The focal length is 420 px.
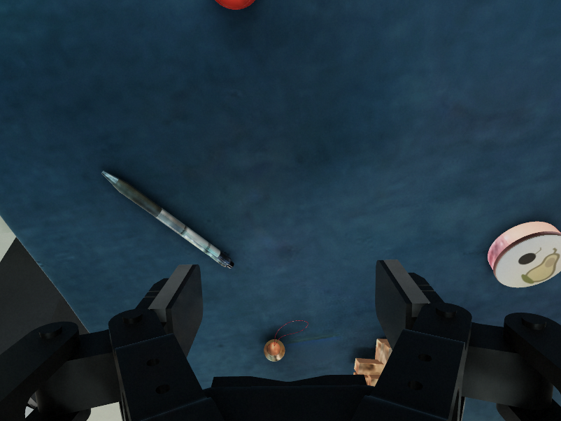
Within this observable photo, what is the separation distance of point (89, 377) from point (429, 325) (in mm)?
83

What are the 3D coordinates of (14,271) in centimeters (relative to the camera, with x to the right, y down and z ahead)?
(-43.6, 10.0, 67.9)

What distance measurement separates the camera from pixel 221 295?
1.406 feet

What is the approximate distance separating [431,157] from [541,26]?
0.370 feet

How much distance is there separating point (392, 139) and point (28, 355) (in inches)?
11.40

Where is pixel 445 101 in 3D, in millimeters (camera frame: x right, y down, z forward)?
(123, -82, 311)

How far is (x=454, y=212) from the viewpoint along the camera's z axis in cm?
38.1

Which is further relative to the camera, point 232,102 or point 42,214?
point 42,214

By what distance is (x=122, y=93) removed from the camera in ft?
0.947

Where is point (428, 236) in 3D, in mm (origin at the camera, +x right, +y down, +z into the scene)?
(140, 25, 398)

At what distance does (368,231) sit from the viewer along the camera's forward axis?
388 mm

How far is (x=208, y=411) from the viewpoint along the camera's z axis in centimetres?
6.3

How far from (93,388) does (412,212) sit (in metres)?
0.323

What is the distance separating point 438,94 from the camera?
307 mm

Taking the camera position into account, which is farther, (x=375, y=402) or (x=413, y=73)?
(x=413, y=73)

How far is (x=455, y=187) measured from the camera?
36.3 cm

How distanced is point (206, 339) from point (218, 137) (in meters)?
0.259

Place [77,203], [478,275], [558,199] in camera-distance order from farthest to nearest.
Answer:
1. [478,275]
2. [558,199]
3. [77,203]

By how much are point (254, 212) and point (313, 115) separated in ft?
0.332

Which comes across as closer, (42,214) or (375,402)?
(375,402)

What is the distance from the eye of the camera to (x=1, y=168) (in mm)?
318

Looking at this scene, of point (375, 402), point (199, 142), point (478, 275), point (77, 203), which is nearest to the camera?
point (375, 402)

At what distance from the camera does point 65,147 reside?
1.021ft
